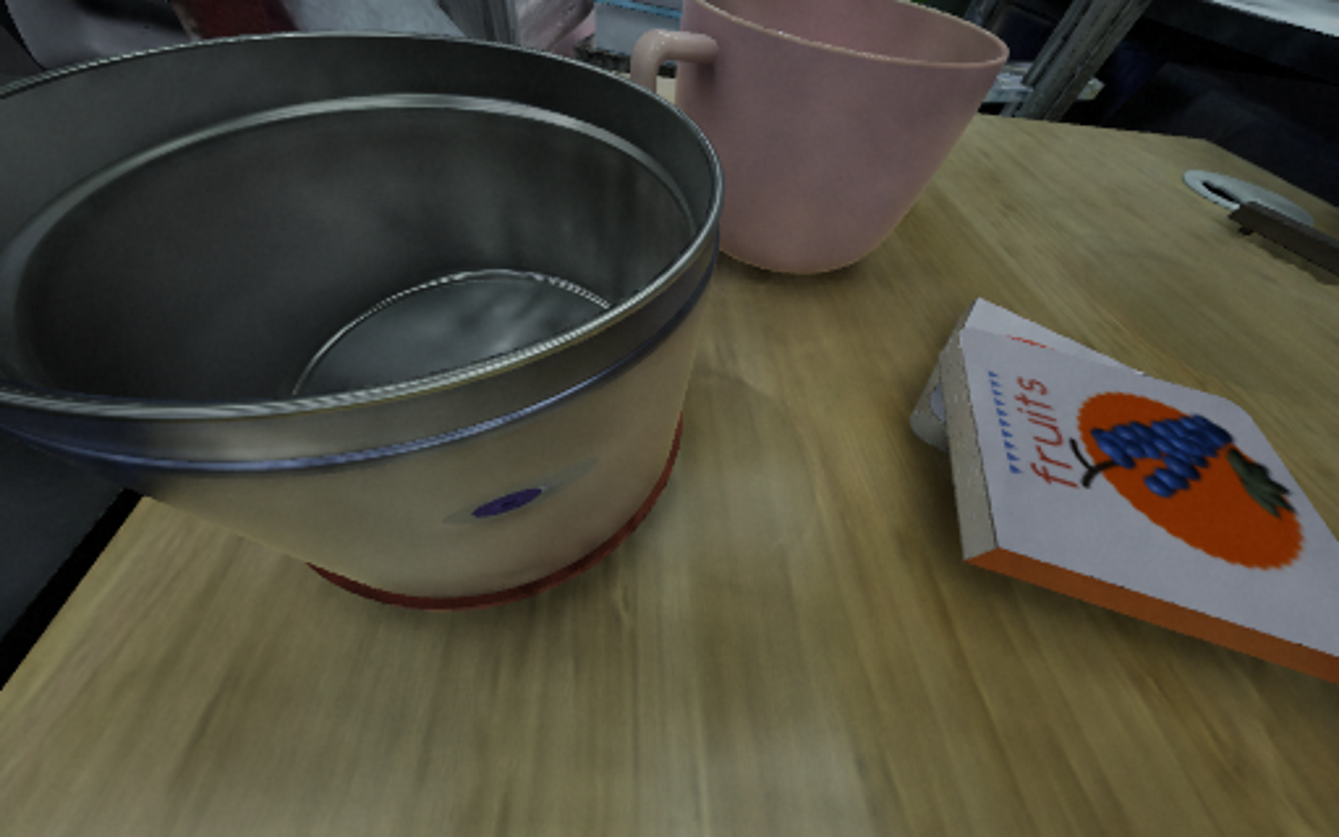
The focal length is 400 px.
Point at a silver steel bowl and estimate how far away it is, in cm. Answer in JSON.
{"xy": [477, 265], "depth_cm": 13.8}
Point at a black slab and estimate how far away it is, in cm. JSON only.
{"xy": [1295, 236], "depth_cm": 27.4}
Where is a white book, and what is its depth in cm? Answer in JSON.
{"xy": [1217, 519], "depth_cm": 11.3}
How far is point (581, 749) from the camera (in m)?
0.09
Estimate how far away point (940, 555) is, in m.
0.13
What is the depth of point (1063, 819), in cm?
9.3
